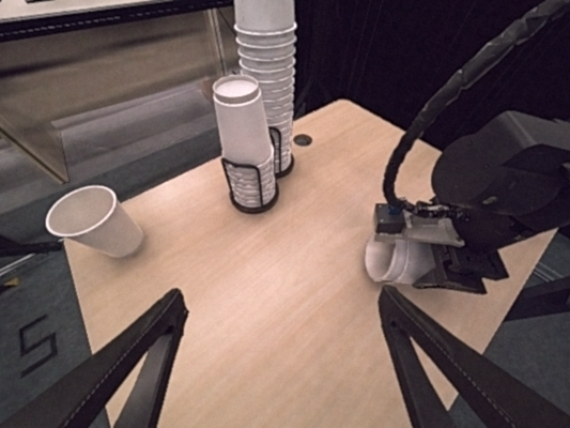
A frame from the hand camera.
distance camera the spot at pixel (263, 370)
Measure in cm. Round it. Just the number.
Answer: 29
Quick one: depth of the spot at pixel (303, 381)? Measure in cm. Round it. Just the number.
Answer: 29
What's the distance to the spot at pixel (142, 310) from the camera position? Measure in cm. Round it. Just the number.
Answer: 33
Give me the range from the camera to the spot at pixel (426, 269). Measure in cm. Round it. Just the number.
Answer: 29
Is the spot at pixel (90, 198) or the spot at pixel (426, 323) the nearer one?
Answer: spot at pixel (426, 323)
